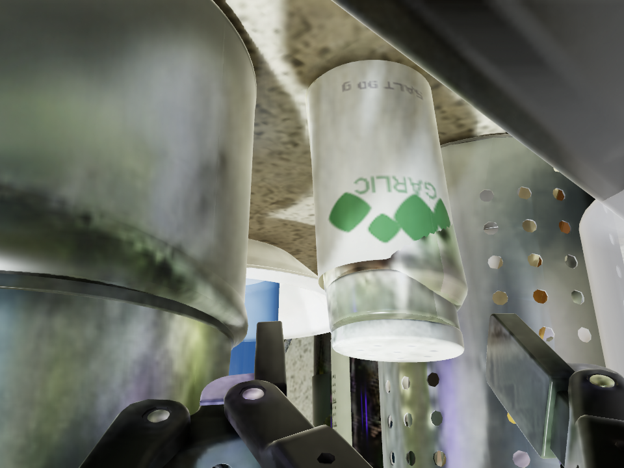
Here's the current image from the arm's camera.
Prompt: Which is nearest the camera out of the seasoning shaker @ column 360, row 190 and the point at column 26, row 230?
A. the seasoning shaker @ column 360, row 190
B. the point at column 26, row 230
Response: B

Prompt: Order the point at column 207, row 85 and the point at column 101, row 345 by distance to the camera: which is closest?
A. the point at column 101, row 345
B. the point at column 207, row 85
Response: A

Prompt: Which object lies further away from the lens, the point at column 230, row 86 or the point at column 48, row 225?
A. the point at column 48, row 225
B. the point at column 230, row 86
Response: B

Prompt: Find the depth of the point at column 97, row 427.
A. 130 millimetres
B. 83 millimetres
Response: A

Prompt: Give me the range from the camera to the point at column 277, row 359.
A. 94 millimetres
B. 64 millimetres
C. 136 millimetres
Response: C

Prompt: Kindly provide the distance between the seasoning shaker @ column 360, row 190 and the point at column 97, row 427.
A. 66 millimetres
B. 101 millimetres
Response: B

